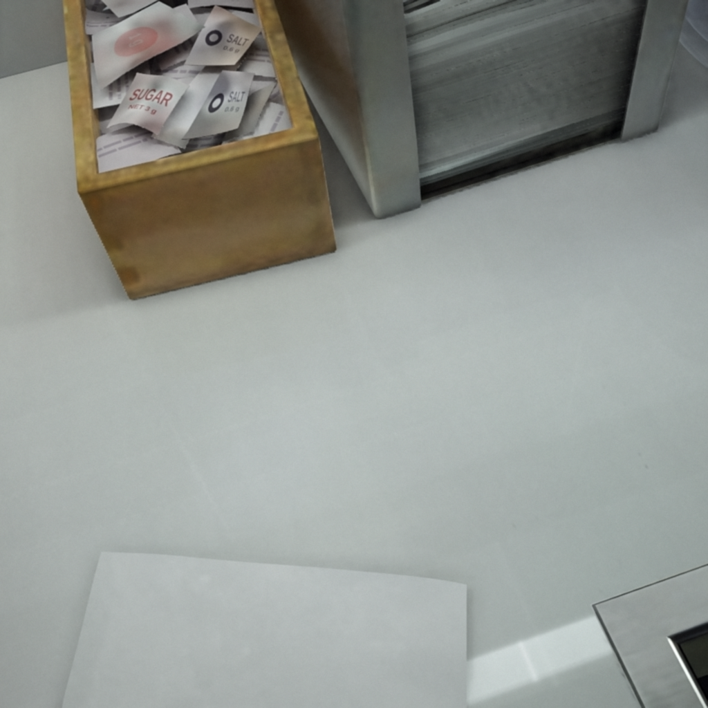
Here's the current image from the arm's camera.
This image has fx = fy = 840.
Prompt: how far away is the metal napkin holder at (368, 127) from the camera in this shot
Give it in m. Reply in plain English.
Response: It's about 0.320 metres away.

Prompt: Is the sugar packet at (146, 109) or is the point at (537, 622) the farther one from the camera? Reply in plain English.
Response: The sugar packet at (146, 109).

Prompt: need distance the point at (662, 91) to the sugar packet at (146, 109)
Give it in m. Reply in plain English.
Response: I get 0.216 metres.

Prompt: Give the depth of the white packet at (148, 32) relative to the camera. Give it in m. Reply in plain English.
Response: 0.347 metres or so.

Prompt: What's the depth of the salt packet at (226, 115) in this frame, in m? Reply in plain English.
Response: 0.312 metres.

Prompt: Let me know the depth of the point at (498, 248). Give it in m. Reply in plain English.
Response: 0.347 metres, roughly.

